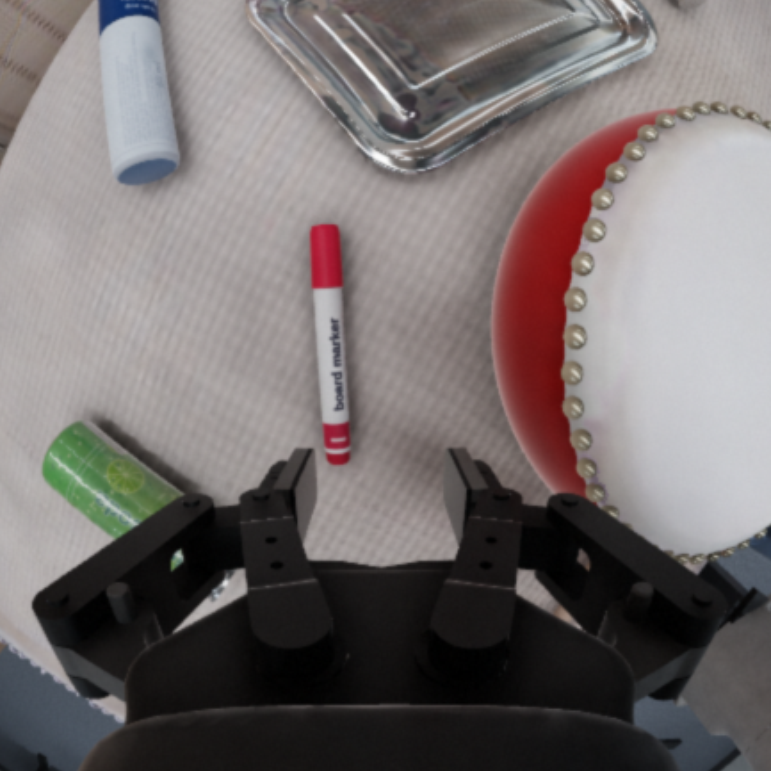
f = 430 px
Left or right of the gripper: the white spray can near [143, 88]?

left

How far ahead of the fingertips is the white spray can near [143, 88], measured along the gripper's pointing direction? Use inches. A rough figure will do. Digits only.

3

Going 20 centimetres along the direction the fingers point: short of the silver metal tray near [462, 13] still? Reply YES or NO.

NO

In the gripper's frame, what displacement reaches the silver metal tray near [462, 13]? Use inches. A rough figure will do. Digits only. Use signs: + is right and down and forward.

2, -10, 5

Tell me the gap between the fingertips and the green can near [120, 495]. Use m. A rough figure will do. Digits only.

0.18

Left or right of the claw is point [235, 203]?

left

